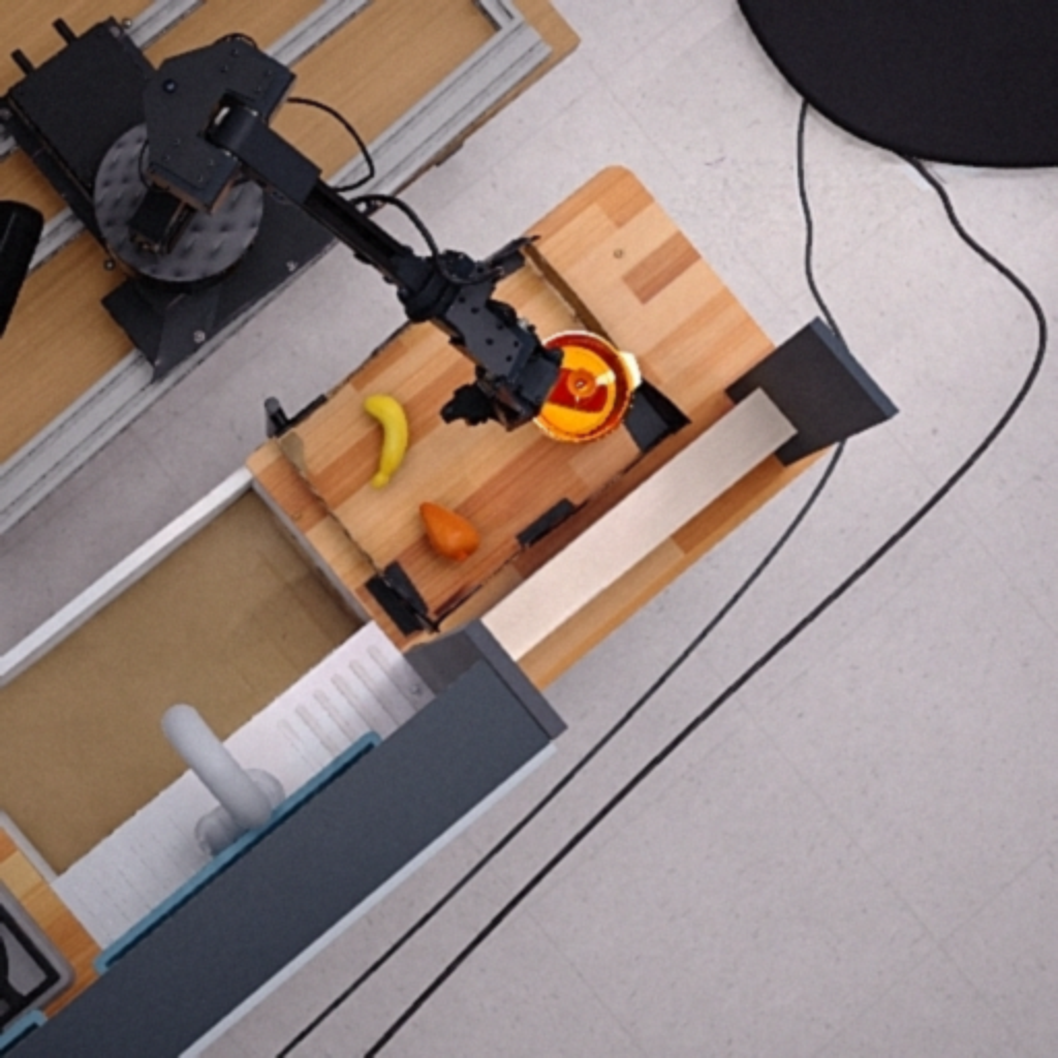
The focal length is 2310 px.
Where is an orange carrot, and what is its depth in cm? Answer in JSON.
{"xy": [441, 532], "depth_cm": 179.0}
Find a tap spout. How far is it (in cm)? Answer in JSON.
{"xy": [251, 804], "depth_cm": 157.7}
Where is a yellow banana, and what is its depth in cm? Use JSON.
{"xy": [391, 449], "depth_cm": 180.6}
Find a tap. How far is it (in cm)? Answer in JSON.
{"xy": [211, 833], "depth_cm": 171.8}
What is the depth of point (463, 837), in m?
2.33
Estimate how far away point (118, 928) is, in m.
1.77
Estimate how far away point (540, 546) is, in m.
1.83
